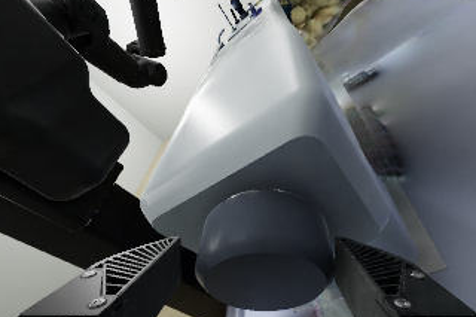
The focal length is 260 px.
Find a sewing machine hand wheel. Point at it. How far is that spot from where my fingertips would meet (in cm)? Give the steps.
Where the fingertips would meet: at (267, 248), depth ≈ 16.1 cm
Sewing machine hand wheel: at (261, 259), depth ≈ 11.8 cm
Forward = object depth − fingertip depth = 11.8 − 16.1 = -4.3 cm
Right of the fingertips ≈ -0.3 cm
Down from the fingertips ≈ -0.6 cm
Straight-line distance = √(forward² + right² + down²) = √((-4.3)² + (-0.3)² + (-0.6)²) = 4.4 cm
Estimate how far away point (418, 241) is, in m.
0.283
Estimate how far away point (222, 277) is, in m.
0.129
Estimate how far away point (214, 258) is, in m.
0.121
